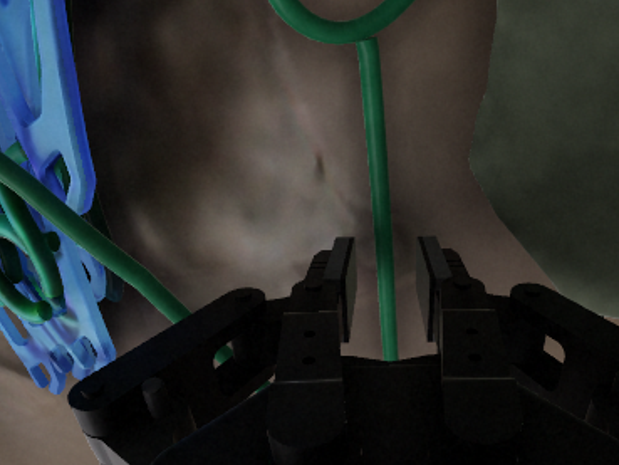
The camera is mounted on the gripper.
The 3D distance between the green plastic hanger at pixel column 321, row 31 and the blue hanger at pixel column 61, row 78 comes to 7.9 cm.
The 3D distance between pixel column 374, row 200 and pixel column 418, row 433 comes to 9.8 cm.
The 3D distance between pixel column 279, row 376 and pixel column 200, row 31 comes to 13.1 cm.
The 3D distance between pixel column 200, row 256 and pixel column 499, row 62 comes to 13.9 cm.
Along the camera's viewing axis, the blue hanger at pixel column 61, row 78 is 11.0 cm out.
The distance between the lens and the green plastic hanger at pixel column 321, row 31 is 12.1 cm.
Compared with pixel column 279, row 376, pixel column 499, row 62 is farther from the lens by 4.8 cm.
